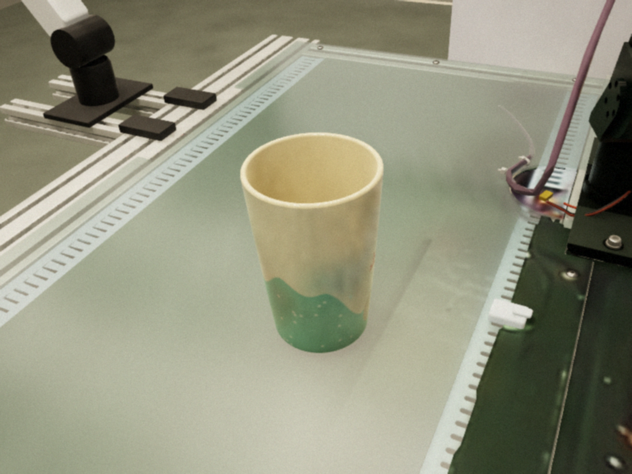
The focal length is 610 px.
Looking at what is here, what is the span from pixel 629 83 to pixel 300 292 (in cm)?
31.2

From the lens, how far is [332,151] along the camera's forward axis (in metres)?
0.429

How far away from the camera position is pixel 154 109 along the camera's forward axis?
33.42 inches

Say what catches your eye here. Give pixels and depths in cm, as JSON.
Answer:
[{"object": "large beige mug", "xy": [317, 290], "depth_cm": 40.0}]

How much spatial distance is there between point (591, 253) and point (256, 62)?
58.7cm

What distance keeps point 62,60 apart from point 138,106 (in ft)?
0.390

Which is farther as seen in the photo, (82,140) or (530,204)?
(82,140)

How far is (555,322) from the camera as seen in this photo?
46.0 cm

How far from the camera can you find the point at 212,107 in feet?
2.635

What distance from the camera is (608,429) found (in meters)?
0.388

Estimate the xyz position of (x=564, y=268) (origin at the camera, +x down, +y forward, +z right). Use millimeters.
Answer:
(26, 507, 206)

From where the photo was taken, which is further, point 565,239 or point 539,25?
point 539,25

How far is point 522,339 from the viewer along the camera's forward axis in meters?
0.448

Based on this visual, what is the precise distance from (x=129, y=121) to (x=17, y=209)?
0.611 feet

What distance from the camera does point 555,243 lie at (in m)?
0.535

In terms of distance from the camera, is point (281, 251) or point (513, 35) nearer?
point (281, 251)

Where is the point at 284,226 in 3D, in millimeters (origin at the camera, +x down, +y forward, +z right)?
(-6, 369, -19)

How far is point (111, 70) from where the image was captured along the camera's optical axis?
2.633ft
